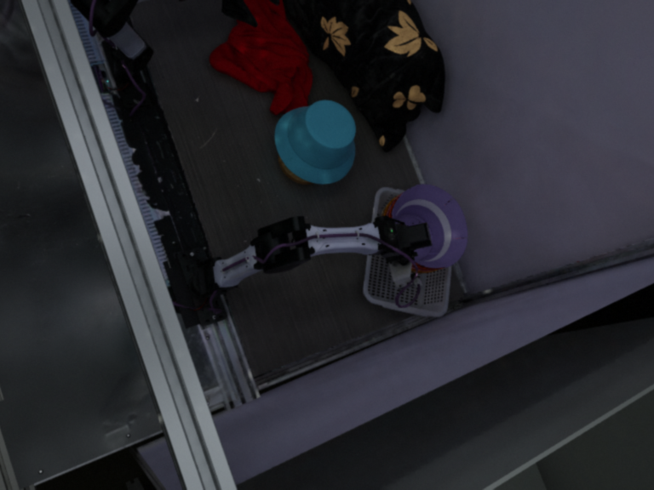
How far away from the viewer does the turquoise hat at <328, 153> sit in m? Digits only.
Answer: 1.5
How far away from the viewer does the white plastic bin at <427, 308> sit in m? Digits only.
Answer: 1.7
How far away from the viewer does the spot at pixel <118, 141> sit in m? Digits only.
Answer: 1.6
How far away from the viewer does the black pillow at <365, 48> sit in m? Digits only.
Answer: 1.6
